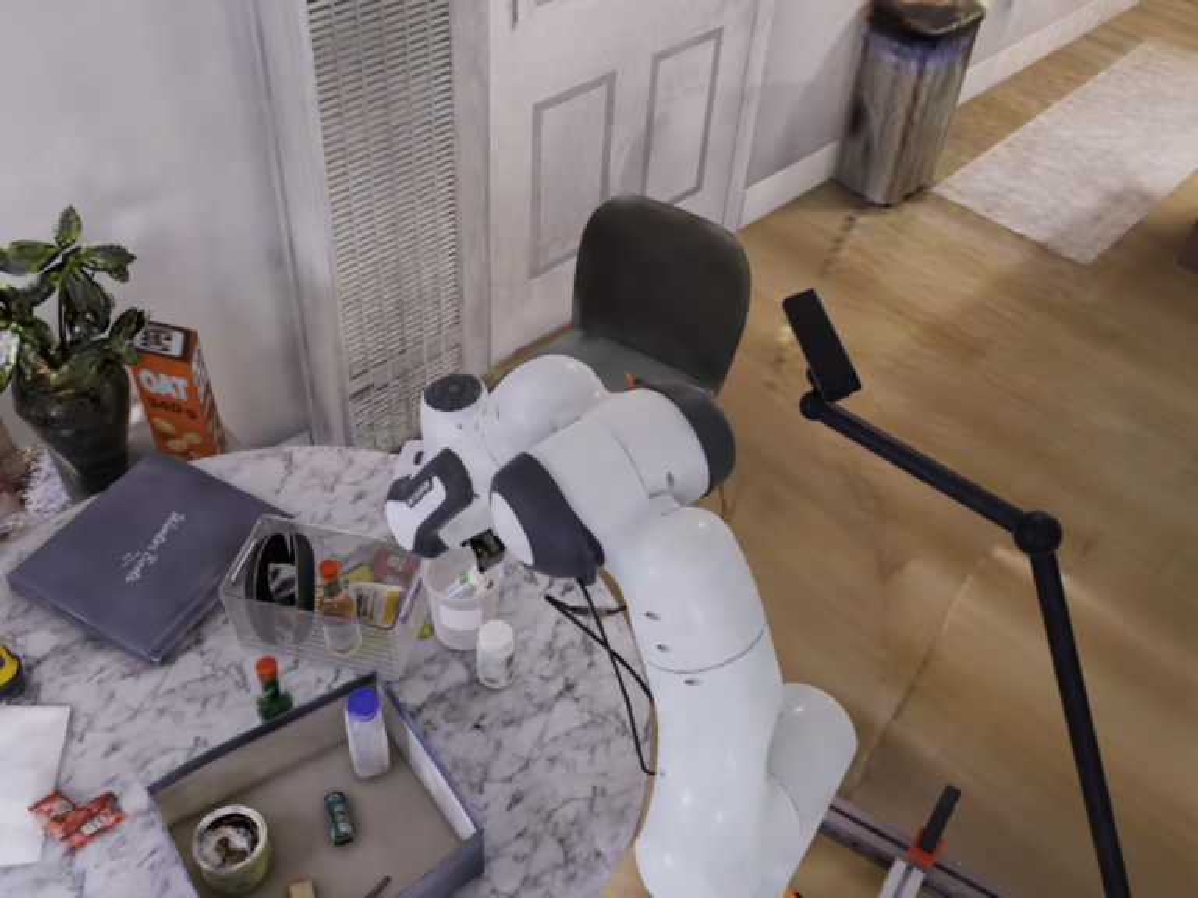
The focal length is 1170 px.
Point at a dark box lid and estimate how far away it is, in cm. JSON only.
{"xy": [120, 571], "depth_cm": 173.3}
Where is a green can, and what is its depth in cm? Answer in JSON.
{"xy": [239, 872], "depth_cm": 139.2}
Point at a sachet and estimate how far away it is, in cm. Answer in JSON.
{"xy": [92, 806], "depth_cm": 148.5}
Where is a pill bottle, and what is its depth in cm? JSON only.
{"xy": [490, 668], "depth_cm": 162.4}
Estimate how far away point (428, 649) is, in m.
1.701
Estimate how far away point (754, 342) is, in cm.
345.3
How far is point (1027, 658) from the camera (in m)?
2.682
